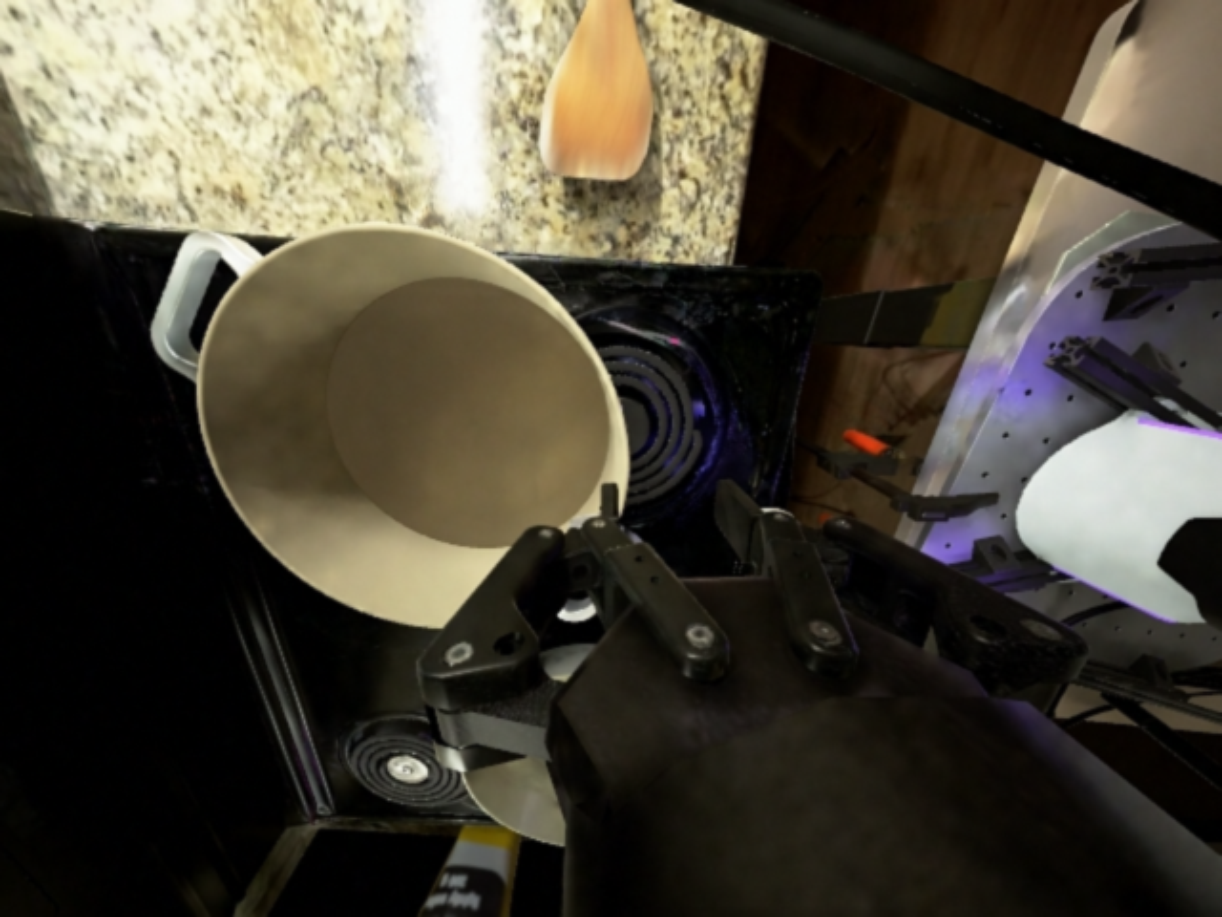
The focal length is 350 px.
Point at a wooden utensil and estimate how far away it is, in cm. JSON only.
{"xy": [592, 132], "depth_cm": 27.9}
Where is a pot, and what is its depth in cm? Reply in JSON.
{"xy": [400, 404], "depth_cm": 27.8}
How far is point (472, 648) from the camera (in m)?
0.073
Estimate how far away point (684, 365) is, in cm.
32.1
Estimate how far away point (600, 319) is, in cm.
29.2
